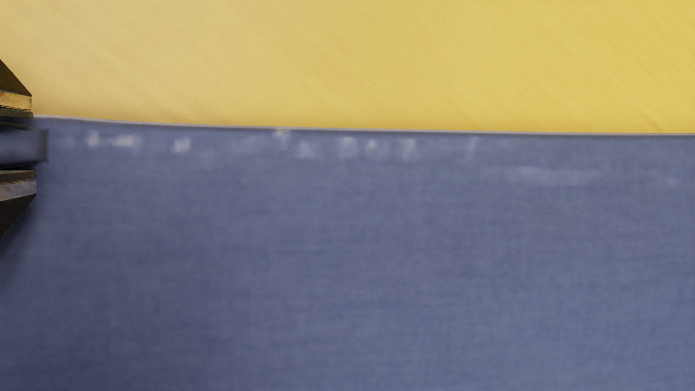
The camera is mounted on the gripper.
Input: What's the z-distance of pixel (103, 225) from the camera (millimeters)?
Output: 177 mm.
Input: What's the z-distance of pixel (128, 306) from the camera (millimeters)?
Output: 182 mm.
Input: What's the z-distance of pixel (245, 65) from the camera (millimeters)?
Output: 194 mm.
